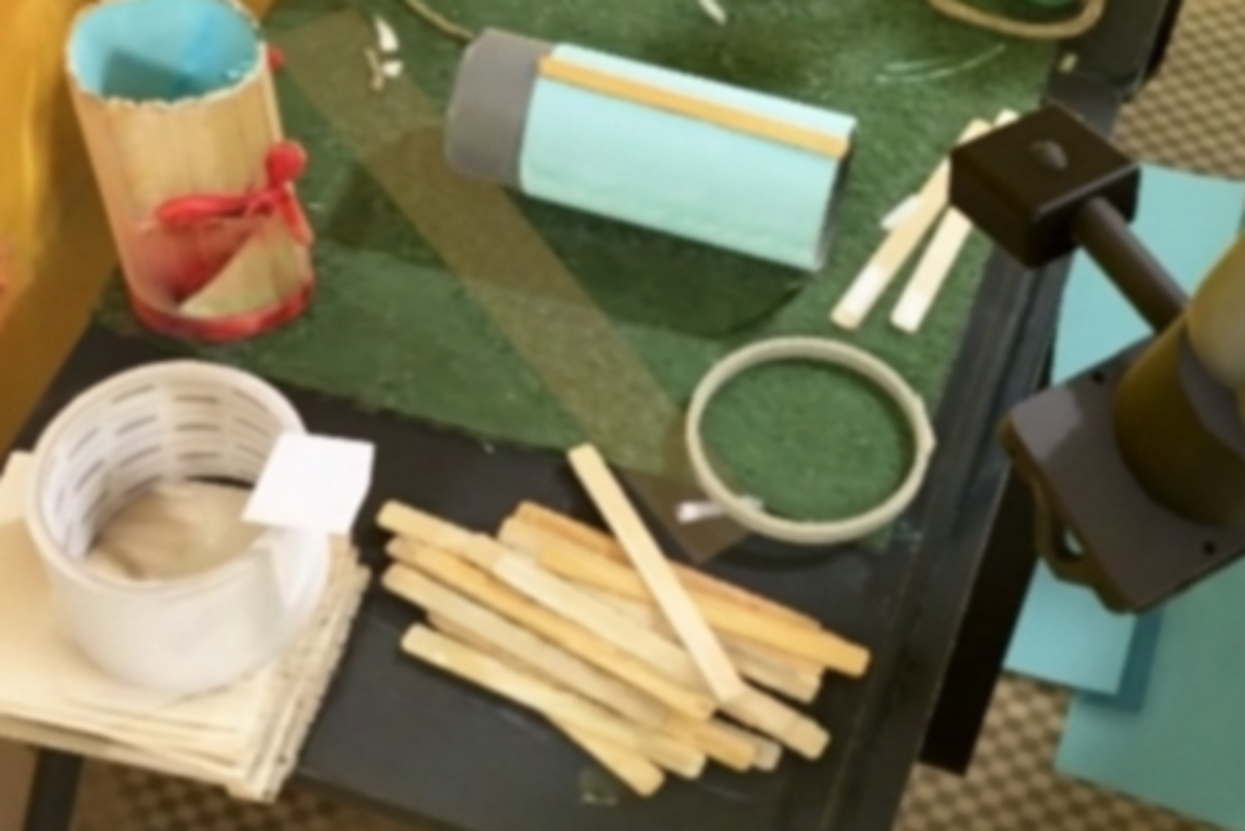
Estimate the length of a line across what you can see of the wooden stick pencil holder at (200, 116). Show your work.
Real size ≈ 7.2 cm
Edges: (98, 183), (282, 137)
Size in pixels = sqrt((282 - 98)^2 + (183 - 137)^2) = 190 px
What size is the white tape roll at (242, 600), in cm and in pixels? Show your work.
Real size ≈ 11.3 cm
Edges: (106, 668), (251, 378)
Size in pixels = sqrt((251 - 106)^2 + (668 - 378)^2) = 324 px
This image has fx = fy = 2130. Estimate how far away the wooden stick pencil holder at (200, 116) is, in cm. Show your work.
Distance from the camera = focal length * real size / size in pixels = 2130 * 7.2 / 190 = 80.7 cm
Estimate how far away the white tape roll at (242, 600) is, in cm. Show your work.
Distance from the camera = focal length * real size / size in pixels = 2130 * 11.3 / 324 = 74.3 cm
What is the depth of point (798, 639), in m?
0.796
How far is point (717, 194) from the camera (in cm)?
85.9
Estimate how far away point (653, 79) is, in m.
0.872
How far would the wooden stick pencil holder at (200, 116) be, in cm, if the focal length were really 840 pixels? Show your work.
Distance from the camera = focal length * real size / size in pixels = 840 * 7.2 / 190 = 31.8 cm
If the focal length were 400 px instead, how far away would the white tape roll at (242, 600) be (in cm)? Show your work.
Distance from the camera = focal length * real size / size in pixels = 400 * 11.3 / 324 = 14.0 cm
